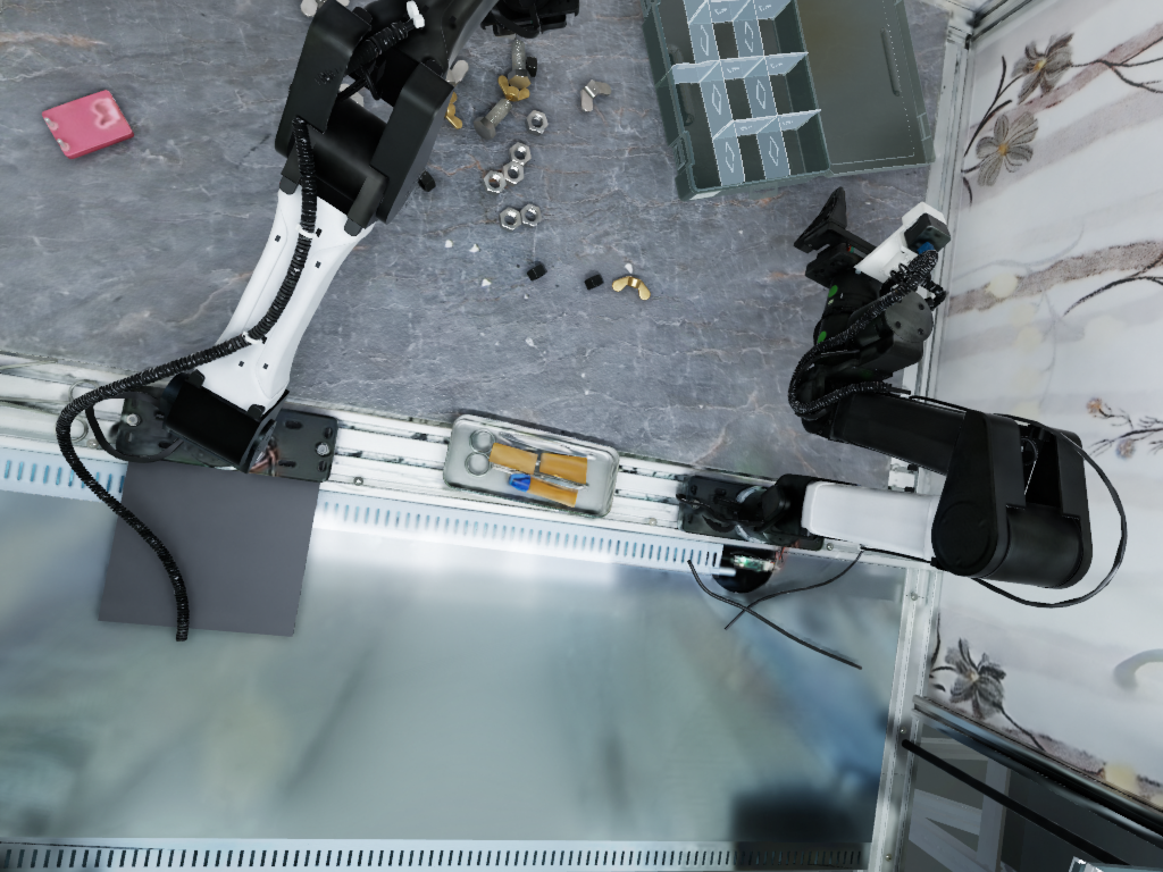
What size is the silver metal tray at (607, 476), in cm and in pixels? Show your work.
Physical size ≈ 20.2 cm
Opposite edges: (447, 448), (615, 482)
Size in the image = √((615 − 447)² + (482 − 448)²) = 171 px
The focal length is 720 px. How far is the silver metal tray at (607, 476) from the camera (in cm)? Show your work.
Distance from the camera = focal length × physical size / size in the image = 720 × 20.2 / 171 = 85.1 cm
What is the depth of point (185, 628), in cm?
72.8
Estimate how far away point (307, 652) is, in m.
0.775
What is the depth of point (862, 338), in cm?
72.7
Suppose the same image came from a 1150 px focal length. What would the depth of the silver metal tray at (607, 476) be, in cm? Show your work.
Distance from the camera = focal length × physical size / size in the image = 1150 × 20.2 / 171 = 135.8 cm
